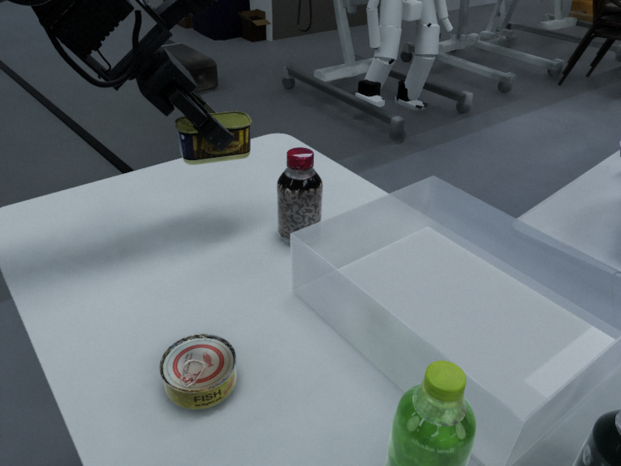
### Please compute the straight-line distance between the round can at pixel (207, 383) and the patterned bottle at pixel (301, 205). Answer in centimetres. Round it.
29 cm.

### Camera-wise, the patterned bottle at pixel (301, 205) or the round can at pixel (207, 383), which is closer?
The round can.

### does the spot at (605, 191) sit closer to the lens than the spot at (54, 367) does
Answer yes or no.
No.

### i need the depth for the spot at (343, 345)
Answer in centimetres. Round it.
62 cm.

